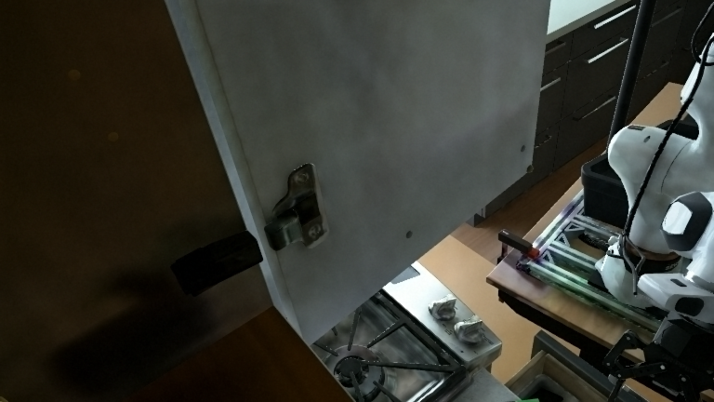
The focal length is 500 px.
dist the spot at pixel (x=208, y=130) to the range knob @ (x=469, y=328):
30.0 in
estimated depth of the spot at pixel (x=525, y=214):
98.4 in
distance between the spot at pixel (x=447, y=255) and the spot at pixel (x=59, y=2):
88.5 in
